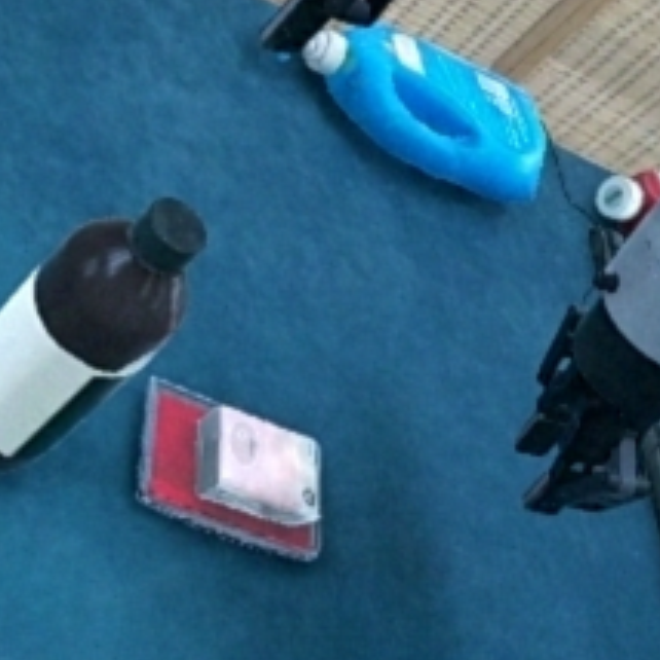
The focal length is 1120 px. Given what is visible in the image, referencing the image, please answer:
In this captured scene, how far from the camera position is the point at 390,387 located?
0.838 metres

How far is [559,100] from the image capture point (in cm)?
157.7

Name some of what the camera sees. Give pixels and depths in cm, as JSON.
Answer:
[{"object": "small rectangular pack", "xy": [242, 461], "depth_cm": 65.4}, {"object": "flat red rectangle", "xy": [177, 445], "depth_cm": 66.1}, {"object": "blue pump bottle", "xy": [473, 134], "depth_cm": 99.2}, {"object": "dark brown bottle", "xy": [41, 331], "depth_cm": 49.5}]

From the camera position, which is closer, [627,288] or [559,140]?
[627,288]

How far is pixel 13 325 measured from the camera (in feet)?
1.673

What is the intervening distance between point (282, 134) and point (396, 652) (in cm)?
42.1

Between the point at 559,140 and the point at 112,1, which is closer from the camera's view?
the point at 112,1

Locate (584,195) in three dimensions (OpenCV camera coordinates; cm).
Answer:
(25.9, -13.9, 120.2)

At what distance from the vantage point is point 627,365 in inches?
24.51

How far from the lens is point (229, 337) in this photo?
0.755 m

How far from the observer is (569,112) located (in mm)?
1599

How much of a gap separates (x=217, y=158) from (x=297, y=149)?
0.095 metres

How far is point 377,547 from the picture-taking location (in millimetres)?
746

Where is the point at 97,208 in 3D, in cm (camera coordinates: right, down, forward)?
(-15.5, -8.2, 73.6)

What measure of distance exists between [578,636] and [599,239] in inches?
17.56

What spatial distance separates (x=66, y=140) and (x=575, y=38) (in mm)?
919

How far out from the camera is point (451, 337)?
3.020 ft
